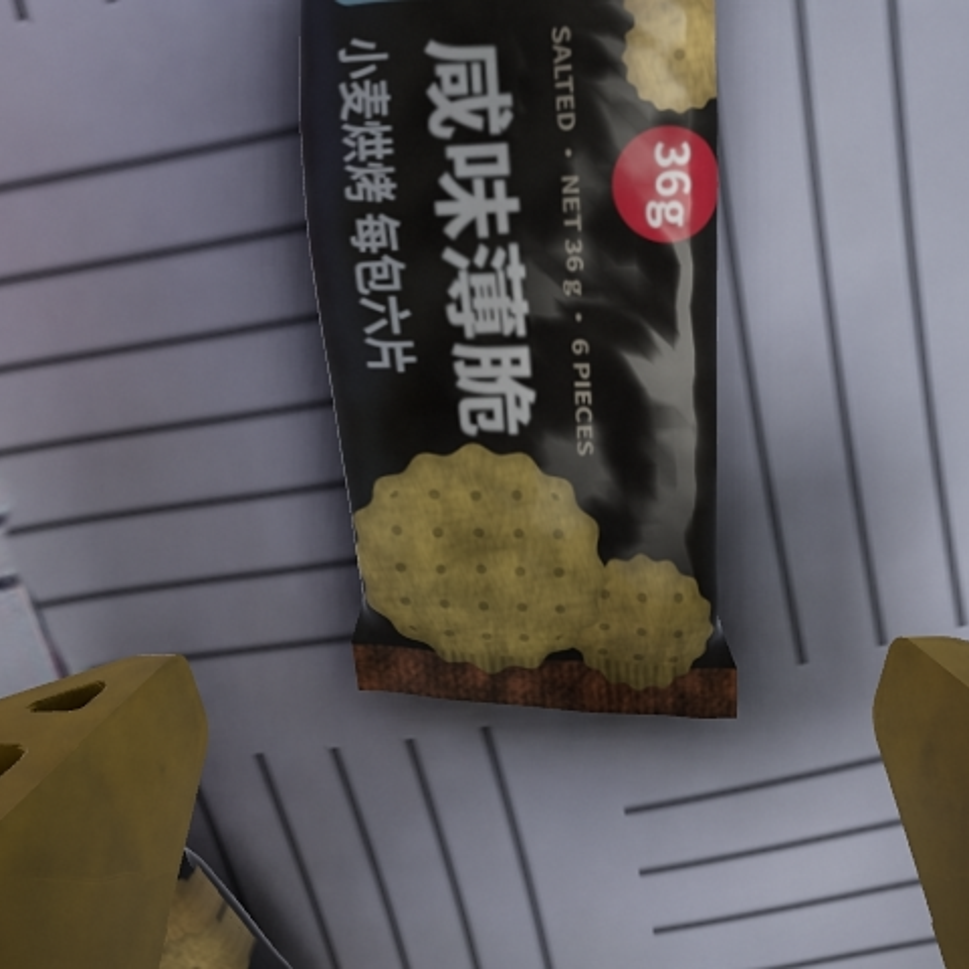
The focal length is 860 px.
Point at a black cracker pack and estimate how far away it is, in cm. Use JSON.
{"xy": [566, 479], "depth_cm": 11.9}
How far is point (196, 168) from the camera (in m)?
0.12
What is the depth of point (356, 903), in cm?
15.7
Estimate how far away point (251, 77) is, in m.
0.12
